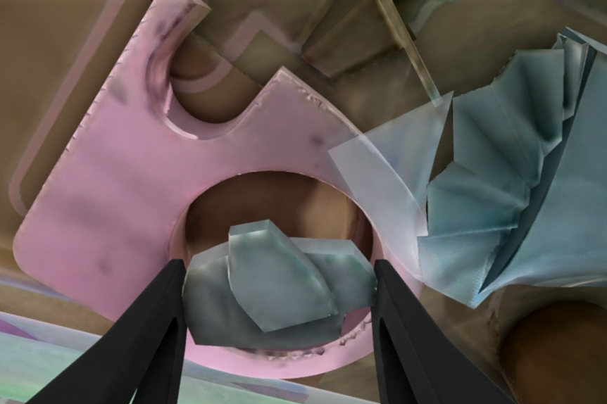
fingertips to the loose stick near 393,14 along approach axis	0.05 metres
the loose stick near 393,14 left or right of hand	right
